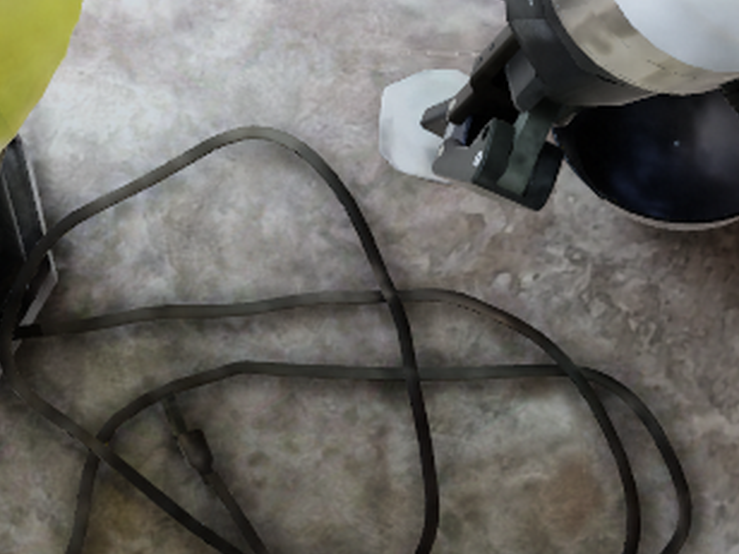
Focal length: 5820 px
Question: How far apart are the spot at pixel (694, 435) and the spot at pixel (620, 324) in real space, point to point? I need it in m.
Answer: approx 0.05 m

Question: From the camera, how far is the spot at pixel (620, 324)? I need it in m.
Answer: The spot at pixel (620, 324) sits about 2.08 m away.

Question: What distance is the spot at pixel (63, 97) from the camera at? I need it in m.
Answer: 2.11 m, roughly.

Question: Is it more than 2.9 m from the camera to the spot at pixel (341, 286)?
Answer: no

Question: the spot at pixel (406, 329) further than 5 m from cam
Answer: no

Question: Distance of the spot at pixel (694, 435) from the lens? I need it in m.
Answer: The camera is 2.07 m from the spot at pixel (694, 435).

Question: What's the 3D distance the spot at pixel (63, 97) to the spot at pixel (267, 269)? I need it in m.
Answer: Approximately 0.10 m.

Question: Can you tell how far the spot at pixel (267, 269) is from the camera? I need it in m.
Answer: I'd say 2.09 m.

